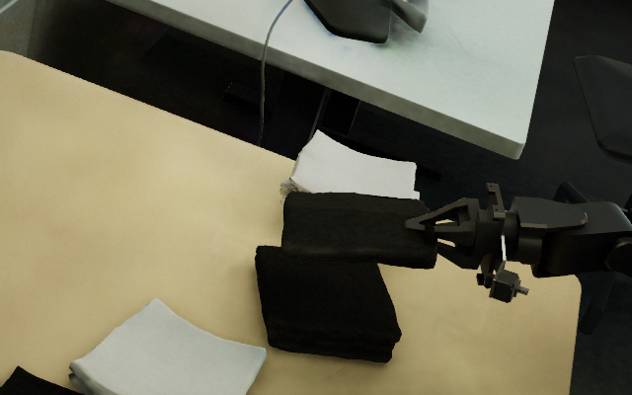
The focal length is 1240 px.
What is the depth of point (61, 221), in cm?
149.0
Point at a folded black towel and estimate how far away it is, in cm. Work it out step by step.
Pixel: (340, 238)
Endpoints: (283, 224), (434, 233)
Size in pixels = √((434 − 283)² + (233 − 224)²) = 151 px
Physical size ≈ 16.8 cm
Distance = focal length × physical size / size in pixels = 1240 × 16.8 / 151 = 138.0 cm
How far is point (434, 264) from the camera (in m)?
1.333
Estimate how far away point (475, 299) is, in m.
1.601
